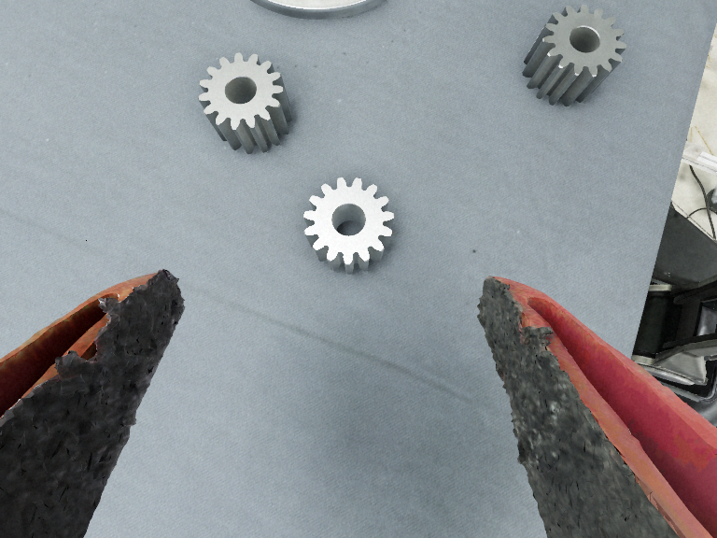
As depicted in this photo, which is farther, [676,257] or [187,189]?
[676,257]

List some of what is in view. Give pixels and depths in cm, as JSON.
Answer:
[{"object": "silver gear", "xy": [331, 208], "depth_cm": 17.4}]

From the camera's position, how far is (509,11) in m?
0.224

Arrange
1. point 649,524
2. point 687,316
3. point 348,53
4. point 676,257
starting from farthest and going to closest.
point 676,257 > point 687,316 > point 348,53 > point 649,524

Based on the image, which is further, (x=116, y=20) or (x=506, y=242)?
(x=116, y=20)

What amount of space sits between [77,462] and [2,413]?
0.038 ft

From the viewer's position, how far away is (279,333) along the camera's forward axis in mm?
189

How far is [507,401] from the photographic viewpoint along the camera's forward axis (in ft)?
0.600

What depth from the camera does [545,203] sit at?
0.202m

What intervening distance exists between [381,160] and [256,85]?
2.87 inches

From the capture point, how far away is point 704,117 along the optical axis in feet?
3.933

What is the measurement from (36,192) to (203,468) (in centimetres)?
16.9

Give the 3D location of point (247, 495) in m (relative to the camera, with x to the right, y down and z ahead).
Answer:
(-0.051, 0.105, 0.175)

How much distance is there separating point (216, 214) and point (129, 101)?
0.281 feet

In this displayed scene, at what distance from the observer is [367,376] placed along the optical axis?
0.607 feet

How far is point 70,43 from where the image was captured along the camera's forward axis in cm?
22.0

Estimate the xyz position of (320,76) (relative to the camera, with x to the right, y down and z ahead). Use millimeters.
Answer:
(-22, -110, 216)

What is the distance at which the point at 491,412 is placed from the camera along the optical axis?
7.16 inches
